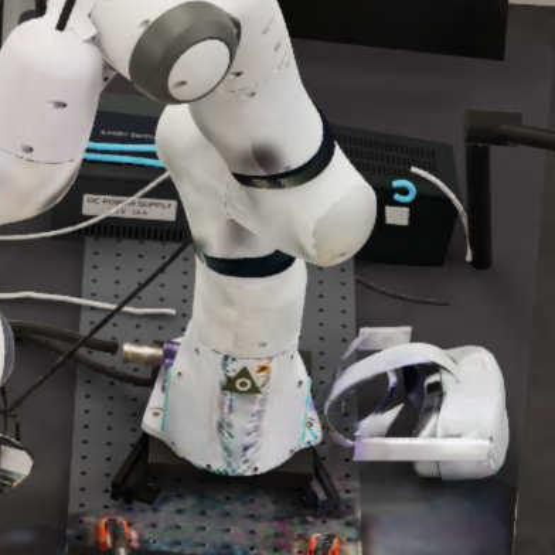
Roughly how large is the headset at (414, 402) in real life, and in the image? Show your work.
Physical size ≈ 19.0 cm
Endpoints: (331, 380), (508, 427)
Apparent size = √((508 − 331)² + (427 − 380)²) = 183 px
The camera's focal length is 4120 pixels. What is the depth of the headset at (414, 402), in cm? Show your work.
Depth = focal length × physical size / apparent size = 4120 × 19.0 / 183 = 427.8 cm
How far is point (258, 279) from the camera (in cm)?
410.7
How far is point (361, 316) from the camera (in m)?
4.528
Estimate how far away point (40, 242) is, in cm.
460.3
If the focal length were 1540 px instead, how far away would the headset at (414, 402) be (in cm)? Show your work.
Depth = focal length × physical size / apparent size = 1540 × 19.0 / 183 = 159.9 cm
